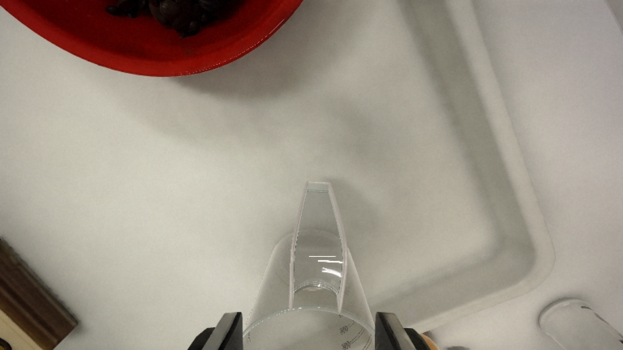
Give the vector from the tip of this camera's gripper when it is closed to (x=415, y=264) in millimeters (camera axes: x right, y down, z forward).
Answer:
(89, 12, 112)

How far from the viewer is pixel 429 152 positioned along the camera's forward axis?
7.28 inches

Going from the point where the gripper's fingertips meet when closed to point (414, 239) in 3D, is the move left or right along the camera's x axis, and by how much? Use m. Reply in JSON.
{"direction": "right", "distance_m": 0.085}

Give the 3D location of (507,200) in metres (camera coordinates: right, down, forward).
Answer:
(0.134, 0.018, 0.177)

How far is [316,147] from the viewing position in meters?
0.184

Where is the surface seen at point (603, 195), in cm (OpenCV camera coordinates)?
(22.8, 1.6, 20.2)

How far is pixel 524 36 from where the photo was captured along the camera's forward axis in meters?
0.164

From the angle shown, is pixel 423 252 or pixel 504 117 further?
pixel 423 252

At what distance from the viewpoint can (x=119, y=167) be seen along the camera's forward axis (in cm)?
18.9

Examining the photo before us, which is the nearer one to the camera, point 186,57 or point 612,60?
point 186,57

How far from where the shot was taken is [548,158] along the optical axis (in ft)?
0.628

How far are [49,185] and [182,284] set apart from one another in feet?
0.412

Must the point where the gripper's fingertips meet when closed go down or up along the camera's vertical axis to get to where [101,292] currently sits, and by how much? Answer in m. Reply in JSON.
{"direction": "down", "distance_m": 0.040}

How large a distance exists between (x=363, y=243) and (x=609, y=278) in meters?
0.226

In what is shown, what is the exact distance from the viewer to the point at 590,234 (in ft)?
0.702

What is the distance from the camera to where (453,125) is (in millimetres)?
177

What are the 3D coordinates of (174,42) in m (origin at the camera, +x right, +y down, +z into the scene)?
(-0.073, -0.071, 0.138)

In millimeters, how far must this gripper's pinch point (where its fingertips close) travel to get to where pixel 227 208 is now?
120

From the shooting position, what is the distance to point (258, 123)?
0.178 meters

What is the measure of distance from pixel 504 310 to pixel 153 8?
0.357 metres

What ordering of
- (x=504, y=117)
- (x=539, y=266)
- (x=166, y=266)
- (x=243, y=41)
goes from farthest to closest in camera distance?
(x=166, y=266) → (x=539, y=266) → (x=504, y=117) → (x=243, y=41)

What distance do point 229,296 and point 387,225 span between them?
15.3 cm

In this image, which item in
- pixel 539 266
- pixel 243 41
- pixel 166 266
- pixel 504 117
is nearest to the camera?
pixel 243 41

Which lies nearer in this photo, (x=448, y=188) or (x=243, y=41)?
(x=243, y=41)

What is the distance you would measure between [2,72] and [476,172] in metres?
0.326

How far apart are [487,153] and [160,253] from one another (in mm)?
258

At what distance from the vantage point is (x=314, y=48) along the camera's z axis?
0.531 feet
